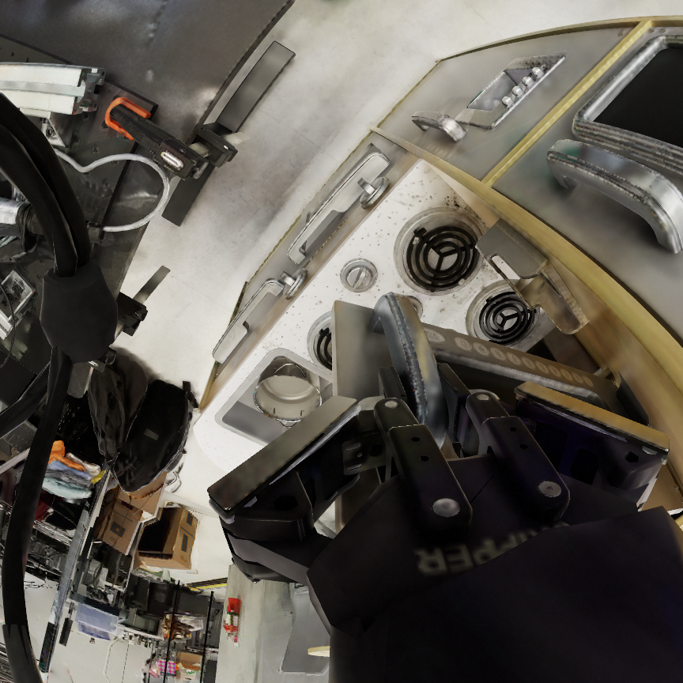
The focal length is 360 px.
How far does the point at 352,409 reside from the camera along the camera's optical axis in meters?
0.119

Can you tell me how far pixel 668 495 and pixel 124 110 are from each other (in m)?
0.542

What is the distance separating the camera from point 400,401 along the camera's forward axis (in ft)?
0.410

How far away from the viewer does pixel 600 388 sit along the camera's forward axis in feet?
0.922

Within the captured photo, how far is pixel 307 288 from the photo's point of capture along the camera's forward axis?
0.518m

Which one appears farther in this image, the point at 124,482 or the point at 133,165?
the point at 124,482

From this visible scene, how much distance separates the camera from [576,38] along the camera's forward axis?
0.795 ft

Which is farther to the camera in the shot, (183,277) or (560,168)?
(183,277)

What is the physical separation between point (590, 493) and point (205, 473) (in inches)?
80.60

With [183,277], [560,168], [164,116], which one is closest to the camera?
[560,168]

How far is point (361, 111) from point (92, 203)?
2.590ft

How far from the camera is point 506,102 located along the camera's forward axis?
0.293 meters

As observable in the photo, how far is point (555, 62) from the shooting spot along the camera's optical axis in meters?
0.253

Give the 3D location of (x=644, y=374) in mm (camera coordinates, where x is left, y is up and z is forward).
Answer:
(-151, -15, 135)

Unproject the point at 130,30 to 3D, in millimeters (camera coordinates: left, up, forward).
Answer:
(176, 270, 190)

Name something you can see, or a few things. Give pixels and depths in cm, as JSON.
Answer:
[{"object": "black cylinder", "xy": [16, 216], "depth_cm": 23.1}, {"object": "grey cable", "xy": [111, 159], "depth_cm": 21.9}, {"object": "dark fabric bag", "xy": [121, 407], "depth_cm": 109.7}]

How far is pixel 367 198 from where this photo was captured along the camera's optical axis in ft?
1.545

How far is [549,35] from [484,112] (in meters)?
0.187
